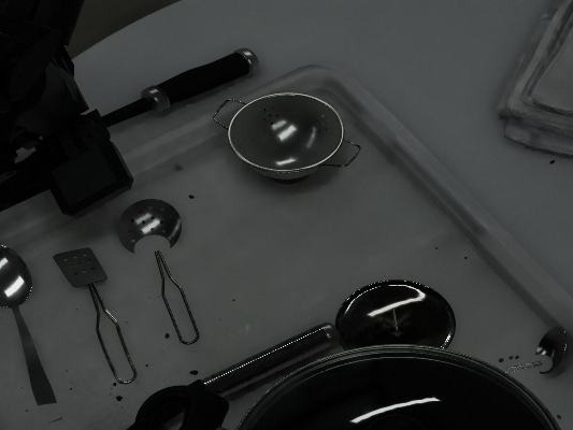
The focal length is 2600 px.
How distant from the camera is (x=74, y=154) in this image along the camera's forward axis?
2087mm

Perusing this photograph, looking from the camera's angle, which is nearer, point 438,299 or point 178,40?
point 438,299

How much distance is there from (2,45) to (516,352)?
0.472 metres

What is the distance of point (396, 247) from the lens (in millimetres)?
2124

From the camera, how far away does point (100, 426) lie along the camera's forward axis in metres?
2.008

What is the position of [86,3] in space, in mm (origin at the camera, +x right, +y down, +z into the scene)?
(-265, -280, 3449)

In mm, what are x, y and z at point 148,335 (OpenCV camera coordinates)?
(-110, 96, 2070)

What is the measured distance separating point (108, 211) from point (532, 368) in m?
0.387

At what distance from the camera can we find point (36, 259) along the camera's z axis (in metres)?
2.131

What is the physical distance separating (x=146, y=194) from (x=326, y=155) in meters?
0.154

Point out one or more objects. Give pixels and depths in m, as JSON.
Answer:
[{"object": "small steel ladle", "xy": [556, 335], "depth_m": 2.032}, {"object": "black ladle spoon", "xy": [157, 96], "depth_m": 2.233}, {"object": "steel bowl strainer", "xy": [295, 154], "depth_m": 2.198}, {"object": "small steel spatula", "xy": [98, 273], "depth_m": 2.113}, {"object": "perforated steel utensil", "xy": [126, 216], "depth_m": 2.143}, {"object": "black pot", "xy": [197, 415], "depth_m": 1.871}]

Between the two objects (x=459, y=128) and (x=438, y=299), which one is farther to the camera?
(x=459, y=128)

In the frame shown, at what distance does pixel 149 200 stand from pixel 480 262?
27.7 centimetres

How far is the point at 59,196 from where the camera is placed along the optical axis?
208.3 cm

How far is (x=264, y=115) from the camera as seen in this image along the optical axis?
7.227ft

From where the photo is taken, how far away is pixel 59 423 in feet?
6.603

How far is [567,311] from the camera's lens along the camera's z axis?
6.692 feet

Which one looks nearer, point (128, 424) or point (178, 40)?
point (128, 424)
